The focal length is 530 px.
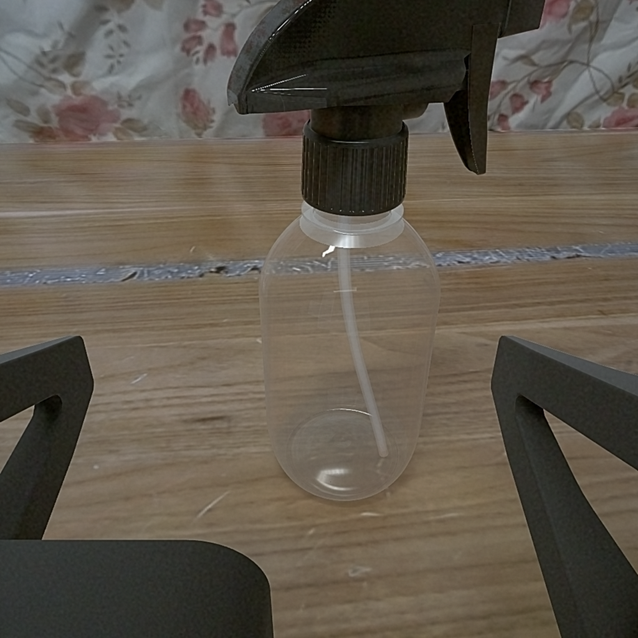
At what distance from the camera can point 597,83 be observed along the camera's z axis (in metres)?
0.577

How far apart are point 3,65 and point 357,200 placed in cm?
50.1

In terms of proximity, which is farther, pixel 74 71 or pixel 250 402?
pixel 74 71

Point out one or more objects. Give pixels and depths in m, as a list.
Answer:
- clear bottle (375, 326): 0.158 m

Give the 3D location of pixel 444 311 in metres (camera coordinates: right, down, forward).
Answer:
(0.076, -0.004, 0.322)

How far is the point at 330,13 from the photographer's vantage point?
0.408 feet

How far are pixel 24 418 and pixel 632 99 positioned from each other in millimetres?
663

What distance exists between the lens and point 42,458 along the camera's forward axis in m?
0.102

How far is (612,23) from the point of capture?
54.8 cm

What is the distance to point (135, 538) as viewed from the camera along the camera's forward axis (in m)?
0.205

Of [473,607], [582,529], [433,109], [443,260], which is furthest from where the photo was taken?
[433,109]

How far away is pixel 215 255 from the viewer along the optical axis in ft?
1.232

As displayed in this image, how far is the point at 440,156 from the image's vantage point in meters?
0.530

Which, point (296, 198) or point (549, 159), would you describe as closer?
point (296, 198)

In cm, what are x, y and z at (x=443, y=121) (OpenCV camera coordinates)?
(13.8, -21.8, 58.7)

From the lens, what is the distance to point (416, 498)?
0.718 feet

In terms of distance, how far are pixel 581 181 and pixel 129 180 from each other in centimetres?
40.8

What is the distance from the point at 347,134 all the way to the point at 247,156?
0.414m
